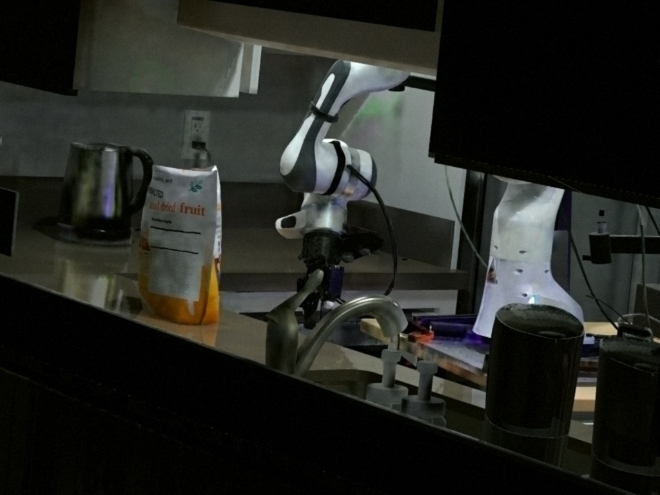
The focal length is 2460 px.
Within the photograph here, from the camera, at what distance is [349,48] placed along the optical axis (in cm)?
345.2

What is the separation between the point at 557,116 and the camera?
113.25 inches

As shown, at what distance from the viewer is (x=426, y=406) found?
3.15 metres

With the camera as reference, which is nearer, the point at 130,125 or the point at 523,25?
the point at 523,25

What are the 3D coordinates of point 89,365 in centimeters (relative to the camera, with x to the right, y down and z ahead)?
(-36.4, 17.9, 371.2)

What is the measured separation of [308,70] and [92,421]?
7.505ft

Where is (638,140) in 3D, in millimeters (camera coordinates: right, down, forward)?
(348, -120, 2769)

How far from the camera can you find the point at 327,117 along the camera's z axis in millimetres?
4481

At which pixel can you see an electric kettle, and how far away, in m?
(107, 202), 5.211 m

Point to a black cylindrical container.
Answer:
(542, 358)

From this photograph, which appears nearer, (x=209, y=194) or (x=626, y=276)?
(x=209, y=194)

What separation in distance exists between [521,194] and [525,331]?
4.733 ft

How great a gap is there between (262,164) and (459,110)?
2.82m

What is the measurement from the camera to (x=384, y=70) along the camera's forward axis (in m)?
4.46

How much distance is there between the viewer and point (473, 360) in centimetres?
430.2

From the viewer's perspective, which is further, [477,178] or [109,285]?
[477,178]

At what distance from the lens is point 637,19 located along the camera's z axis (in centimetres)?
277.0

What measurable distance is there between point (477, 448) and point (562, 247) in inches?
72.66

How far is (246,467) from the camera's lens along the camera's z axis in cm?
339.7
